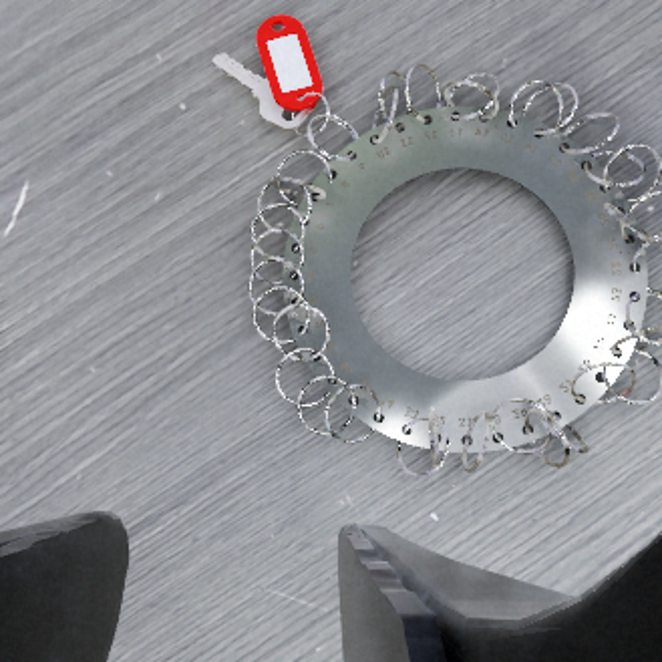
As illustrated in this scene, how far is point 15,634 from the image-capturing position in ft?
0.229

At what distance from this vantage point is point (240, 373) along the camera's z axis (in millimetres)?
288

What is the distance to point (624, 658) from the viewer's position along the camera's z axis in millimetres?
21

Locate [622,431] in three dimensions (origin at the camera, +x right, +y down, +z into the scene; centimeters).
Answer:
(10.9, 3.8, 27.6)

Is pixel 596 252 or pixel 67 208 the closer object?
pixel 596 252

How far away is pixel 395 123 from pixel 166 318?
0.123 meters

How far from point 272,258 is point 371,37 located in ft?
0.363

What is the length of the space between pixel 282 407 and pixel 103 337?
7.9 cm

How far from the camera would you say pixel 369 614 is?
68mm

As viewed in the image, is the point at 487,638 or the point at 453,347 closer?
the point at 487,638

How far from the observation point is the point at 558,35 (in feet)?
1.036

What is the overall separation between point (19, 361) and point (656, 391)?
25.1 centimetres

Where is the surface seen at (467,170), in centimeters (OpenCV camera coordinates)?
(5.6, -6.6, 30.3)

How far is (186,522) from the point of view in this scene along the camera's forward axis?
0.275 metres

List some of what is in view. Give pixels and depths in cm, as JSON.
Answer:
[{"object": "silver keyring", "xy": [453, 149], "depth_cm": 29.9}]

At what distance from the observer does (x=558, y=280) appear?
0.290 metres

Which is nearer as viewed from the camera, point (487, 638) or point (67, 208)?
point (487, 638)

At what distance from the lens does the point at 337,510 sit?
10.77 inches
